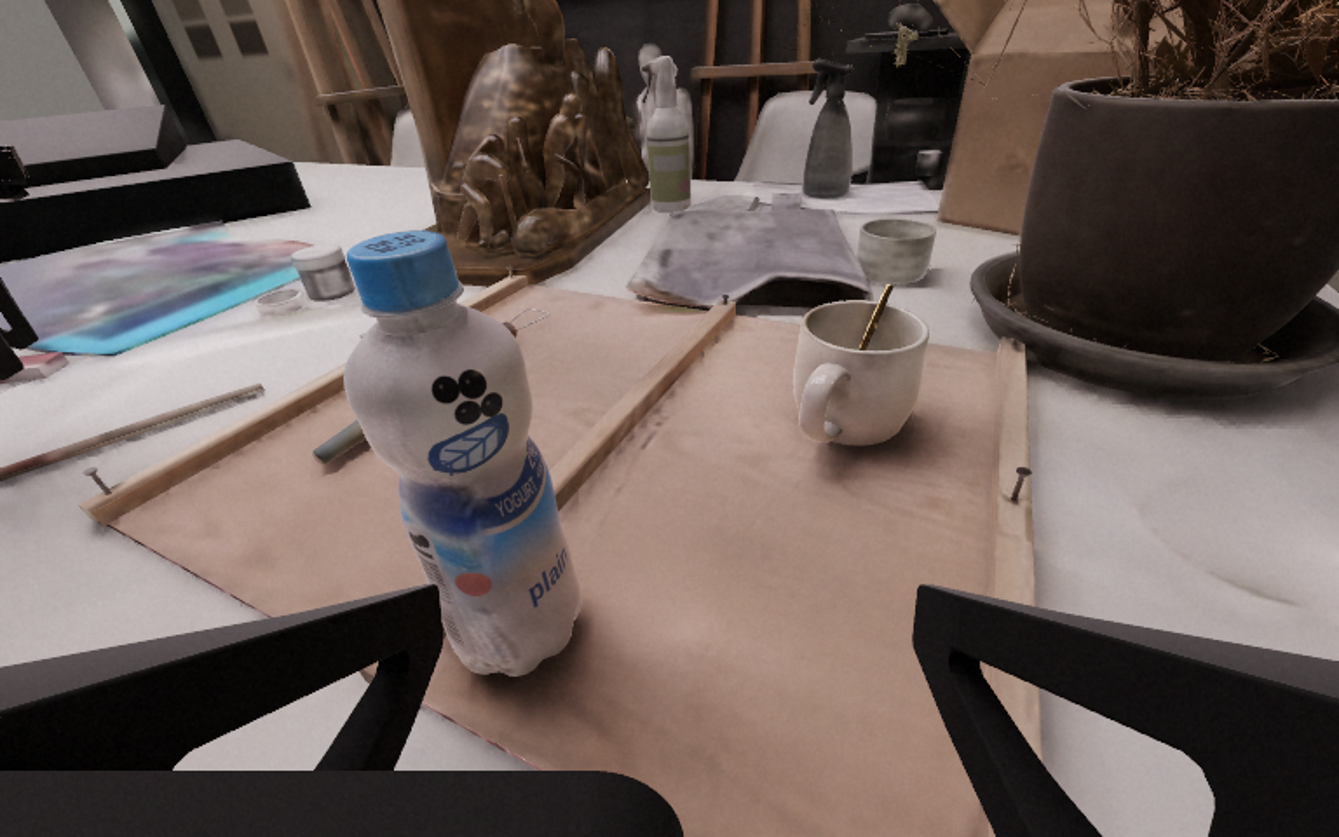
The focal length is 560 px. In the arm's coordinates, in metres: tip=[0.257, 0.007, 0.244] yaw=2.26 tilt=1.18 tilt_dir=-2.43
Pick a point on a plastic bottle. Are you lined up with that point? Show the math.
Plastic bottle: at (468, 466)
Where the gripper would land, going straight down: below the image
Error right in the image ≈ -0.074 m
Error up in the image ≈ 0.080 m
Image right, in the arm's axes = (cos(yaw), sin(yaw)) = (cos(2.26), sin(2.26)) = (-0.636, 0.772)
Image up, in the arm's axes = (-sin(yaw), cos(yaw)) = (-0.772, -0.636)
Move = error right * image right + error up * image up = -0.074 * (-0.636, 0.772) + 0.080 * (-0.772, -0.636) = (-0.015, -0.108) m
Goal = tip + move = (0.257, 0.007) + (-0.015, -0.108) = (0.242, -0.101) m
Distance to move = sqrt((-0.015)^2 + (-0.108)^2) = 0.109 m
Lined up (within 0.02 m)? 0.109 >= 0.02, so no
